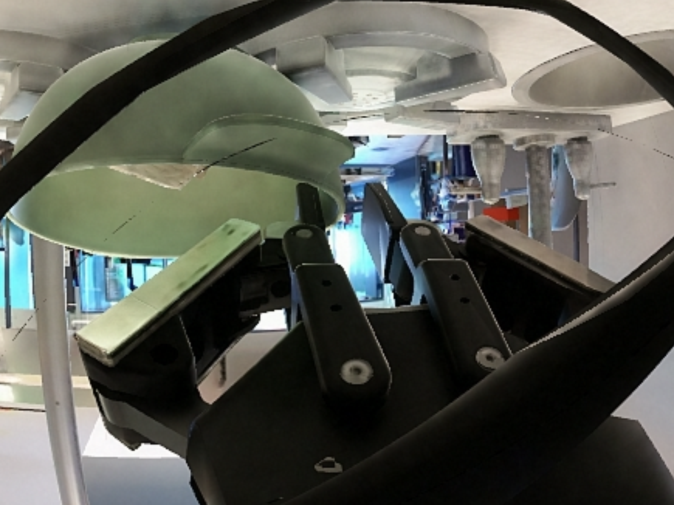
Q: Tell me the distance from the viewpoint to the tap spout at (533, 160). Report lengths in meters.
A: The camera is 0.341 meters from the tap spout at (533, 160).
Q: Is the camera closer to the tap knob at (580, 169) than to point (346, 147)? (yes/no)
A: no
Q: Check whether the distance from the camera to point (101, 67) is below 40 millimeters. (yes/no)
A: no
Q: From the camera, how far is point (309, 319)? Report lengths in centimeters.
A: Looks like 9.0 centimeters.
